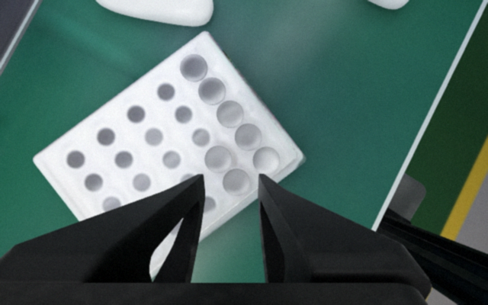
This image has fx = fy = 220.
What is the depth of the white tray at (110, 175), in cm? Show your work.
Real span: about 12.5 cm
Edges: (119, 93), (220, 226)
Apparent span = sqrt((220 - 119)^2 + (226 - 93)^2) = 167 px
Depth = focal length * real span / apparent span = 220 * 12.5 / 167 = 16.5 cm
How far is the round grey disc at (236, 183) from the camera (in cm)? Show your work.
Real span: about 2.0 cm
Edges: (236, 168), (236, 195)
Apparent span = 195 - 168 = 27 px
Depth = focal length * real span / apparent span = 220 * 2.0 / 27 = 16.3 cm
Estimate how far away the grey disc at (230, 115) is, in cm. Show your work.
Real span: about 2.0 cm
Edges: (230, 100), (230, 127)
Apparent span = 127 - 100 = 27 px
Depth = focal length * real span / apparent span = 220 * 2.0 / 27 = 16.3 cm
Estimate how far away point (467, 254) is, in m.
0.390
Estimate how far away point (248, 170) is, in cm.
16.2
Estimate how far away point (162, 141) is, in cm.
16.1
